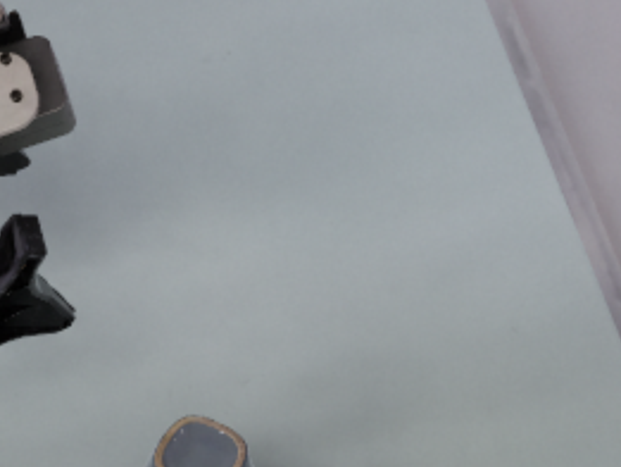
the grey mug at pixel (198, 463) to the spot at pixel (20, 94) dist (m): 0.25
the grey mug at pixel (198, 463) distance from viewpoint (m): 1.36
range to the spot at pixel (20, 94) (m): 1.20
distance from camera to the spot at pixel (17, 277) (m): 1.26
the spot at pixel (546, 137)-the spot at pixel (165, 446) closer to camera: spot at pixel (165, 446)
